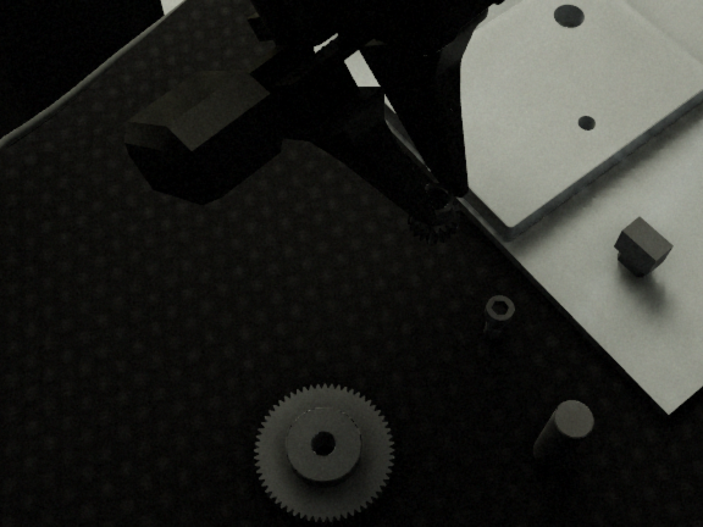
Along the camera's viewing axis, the grey peg seen at (x=551, y=447) is 38.3 centimetres out.
In the depth comparison of the large grey gear seen at (x=365, y=473) and the point at (x=645, y=165), the closer one is the large grey gear seen at (x=365, y=473).
Relative to the camera, the block seen at (x=642, y=249) sits at a depth of 42.2 centimetres.
The 3D distance between the block seen at (x=642, y=249) and the grey peg seen at (x=551, y=447) comes to 10.6 centimetres.
The picture puts the point at (x=283, y=86) at a depth of 31.2 centimetres.
The point at (x=447, y=331) sits 43.8 centimetres from the camera.
Depth comparison of the point at (x=89, y=28) and the point at (x=371, y=212): the farther is the point at (x=89, y=28).
From the viewpoint of this photo, the point at (x=684, y=487) is 40.3 centimetres away.
